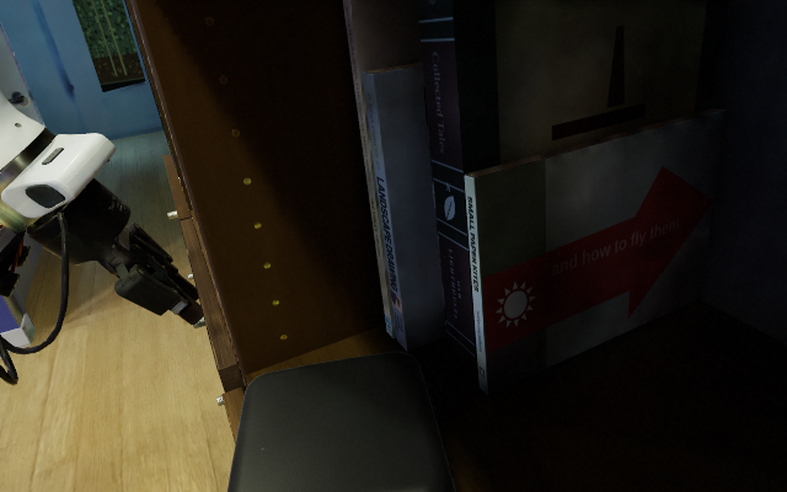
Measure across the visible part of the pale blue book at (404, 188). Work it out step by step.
Real span: about 20.6 cm
Opposite edges: (392, 66), (420, 346)
Span in the image = sqrt((420 - 392)^2 + (346 - 66)^2) = 281 px
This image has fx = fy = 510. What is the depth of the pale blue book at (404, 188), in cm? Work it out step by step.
Depth = focal length * real span / span in the image = 510 * 20.6 / 281 = 37.4 cm
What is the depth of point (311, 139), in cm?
33.9
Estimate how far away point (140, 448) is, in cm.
173.5
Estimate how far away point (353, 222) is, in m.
0.378
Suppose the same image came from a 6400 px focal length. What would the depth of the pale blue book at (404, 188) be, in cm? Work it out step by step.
Depth = focal length * real span / span in the image = 6400 * 20.6 / 281 = 469.2 cm
